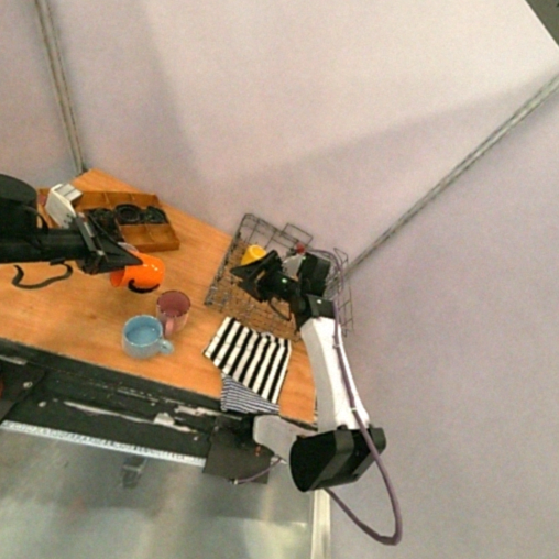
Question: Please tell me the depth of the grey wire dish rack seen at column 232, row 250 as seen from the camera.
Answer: 96.6 cm.

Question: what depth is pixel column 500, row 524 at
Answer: 29.7 cm.

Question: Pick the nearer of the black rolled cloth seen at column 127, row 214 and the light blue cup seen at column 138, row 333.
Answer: The light blue cup.

